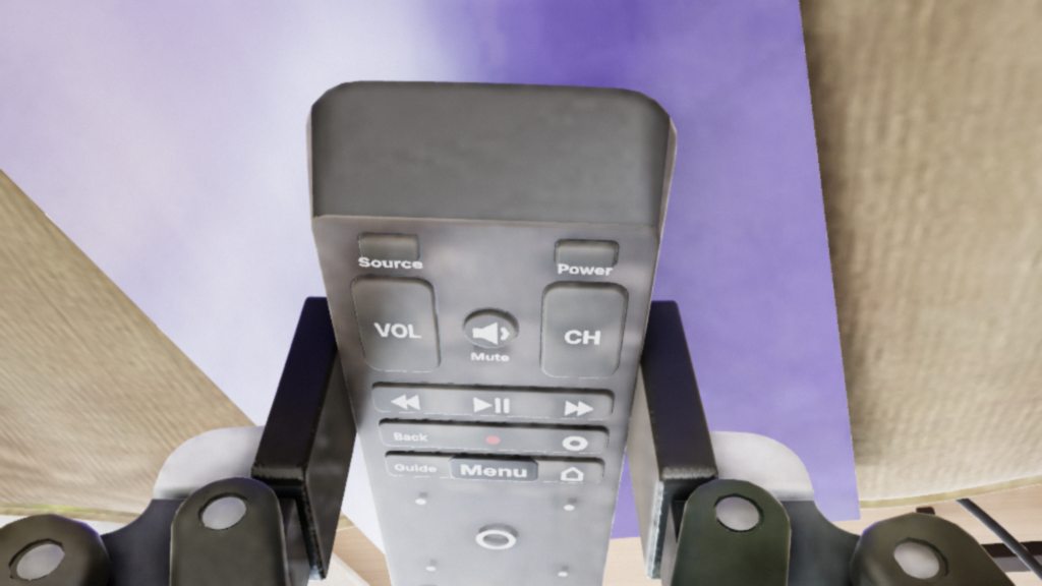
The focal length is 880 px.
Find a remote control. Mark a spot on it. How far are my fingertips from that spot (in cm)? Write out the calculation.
Where the fingertips would meet: at (493, 341), depth ≈ 14.5 cm
Remote control: at (457, 293), depth ≈ 11.5 cm
Ahead = object depth - fingertip depth = 11.5 - 14.5 = -3.0 cm
Right of the fingertips ≈ -0.4 cm
Down from the fingertips ≈ -0.8 cm
Distance = √(ahead² + right² + down²) = √((-3.0)² + (-0.4)² + (-0.8)²) = 3.1 cm
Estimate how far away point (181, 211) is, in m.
0.182
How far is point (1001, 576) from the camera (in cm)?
9.3
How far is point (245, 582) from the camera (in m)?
0.092
